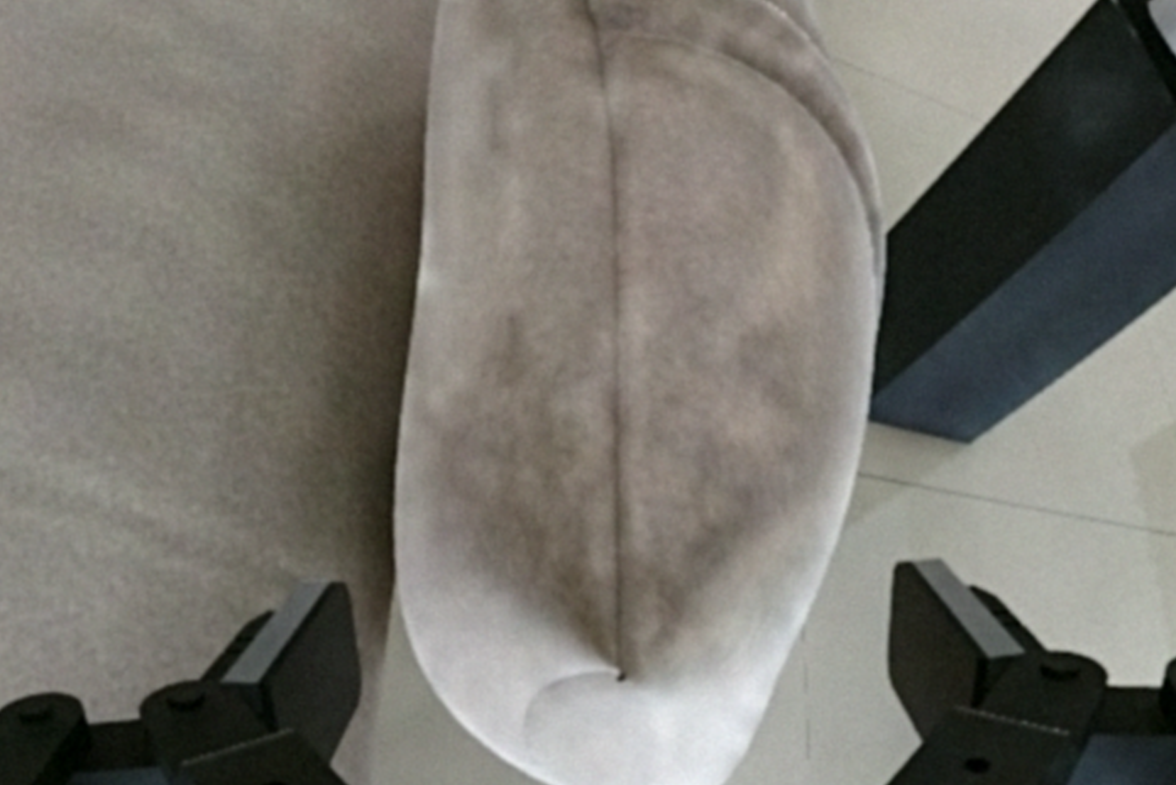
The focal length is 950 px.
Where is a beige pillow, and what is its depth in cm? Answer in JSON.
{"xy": [556, 517], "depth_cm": 11.5}
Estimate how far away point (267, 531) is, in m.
0.216
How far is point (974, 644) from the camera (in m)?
0.107
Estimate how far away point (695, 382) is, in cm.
12.4
